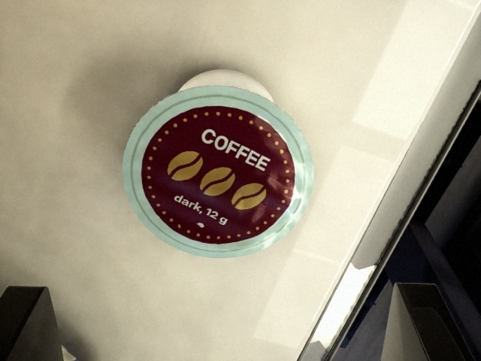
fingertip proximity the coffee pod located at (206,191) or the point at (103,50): The coffee pod located at (206,191).
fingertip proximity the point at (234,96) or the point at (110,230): The point at (234,96).
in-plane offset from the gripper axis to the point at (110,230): Left by 1.8 inches, down by 1.4 inches.
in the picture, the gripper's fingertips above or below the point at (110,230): Below.
